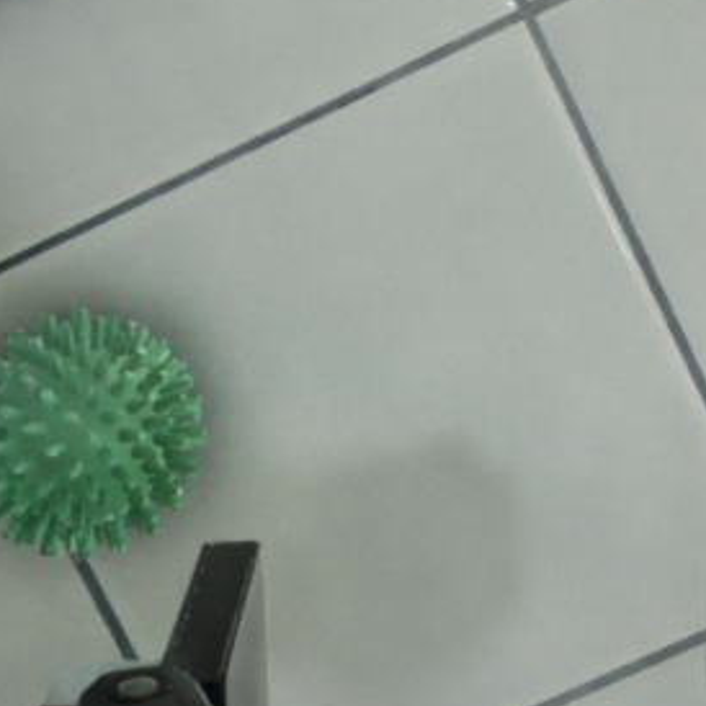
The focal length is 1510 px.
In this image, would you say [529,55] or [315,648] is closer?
[529,55]

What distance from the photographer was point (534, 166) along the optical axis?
0.831 ft

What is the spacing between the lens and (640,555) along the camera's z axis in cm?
26.4

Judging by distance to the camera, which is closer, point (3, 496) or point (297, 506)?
point (3, 496)

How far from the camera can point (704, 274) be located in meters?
0.254

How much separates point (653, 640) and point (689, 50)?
0.103 meters

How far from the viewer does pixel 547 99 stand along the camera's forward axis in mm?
251

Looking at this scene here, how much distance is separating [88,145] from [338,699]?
4.20 inches

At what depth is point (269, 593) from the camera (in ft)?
0.889

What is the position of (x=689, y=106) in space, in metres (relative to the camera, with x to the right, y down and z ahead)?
(0.056, -0.041, 0.249)

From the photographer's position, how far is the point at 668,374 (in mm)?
258

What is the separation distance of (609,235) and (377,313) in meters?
0.042

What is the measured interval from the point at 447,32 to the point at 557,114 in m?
0.023

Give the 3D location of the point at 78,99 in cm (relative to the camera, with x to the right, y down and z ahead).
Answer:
(-4.7, -4.3, 25.8)

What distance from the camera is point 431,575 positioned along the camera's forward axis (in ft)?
0.879

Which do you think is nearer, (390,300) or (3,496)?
(3,496)

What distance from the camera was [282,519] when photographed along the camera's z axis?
268 millimetres
